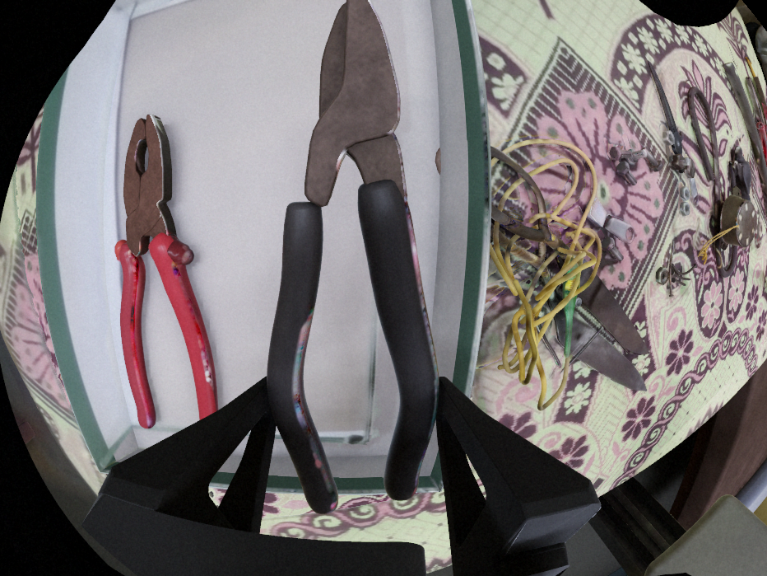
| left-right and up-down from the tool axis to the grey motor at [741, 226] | right by 14.3 in, up by 3.0 in |
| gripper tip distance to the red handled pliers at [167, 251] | 5.1 in |
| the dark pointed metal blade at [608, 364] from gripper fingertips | 9.0 in |
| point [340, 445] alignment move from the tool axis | left by 0.7 in, down by 4.0 in |
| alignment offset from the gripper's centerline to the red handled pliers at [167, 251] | left by 4.2 in, up by 1.6 in |
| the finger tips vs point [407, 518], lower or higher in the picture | higher |
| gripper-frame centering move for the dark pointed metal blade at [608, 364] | right by 8.0 in, down by 2.5 in |
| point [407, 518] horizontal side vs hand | right |
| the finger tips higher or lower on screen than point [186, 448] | higher |
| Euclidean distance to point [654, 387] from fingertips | 12.6 in |
